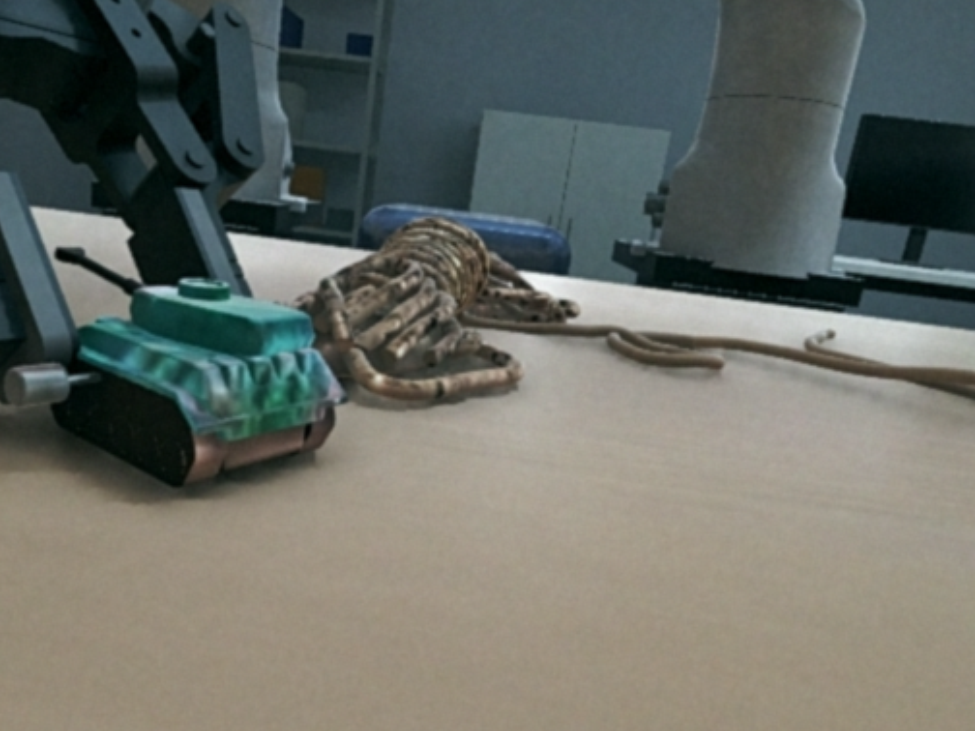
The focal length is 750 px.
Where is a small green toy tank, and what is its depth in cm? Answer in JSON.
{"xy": [207, 380], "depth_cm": 11.7}
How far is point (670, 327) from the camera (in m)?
0.366
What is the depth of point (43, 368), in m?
0.120
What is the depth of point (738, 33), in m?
0.620
